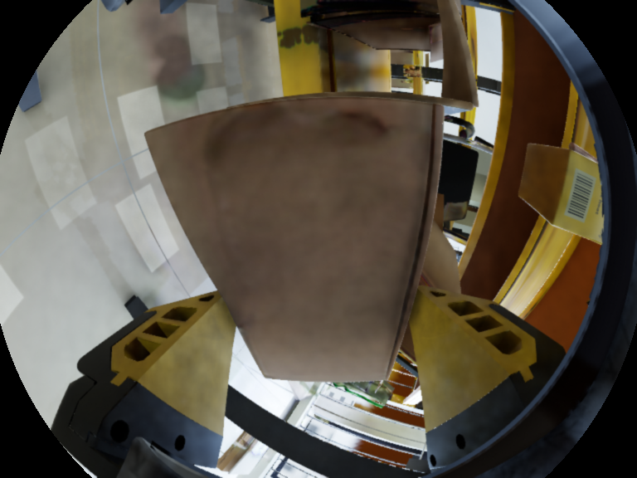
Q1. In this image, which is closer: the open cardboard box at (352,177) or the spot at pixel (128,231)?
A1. the open cardboard box at (352,177)

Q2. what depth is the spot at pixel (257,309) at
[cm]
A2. roughly 8.5 cm

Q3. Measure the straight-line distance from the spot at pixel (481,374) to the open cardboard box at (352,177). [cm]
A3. roughly 6.6 cm

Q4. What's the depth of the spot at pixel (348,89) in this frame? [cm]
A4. roughly 27.9 cm

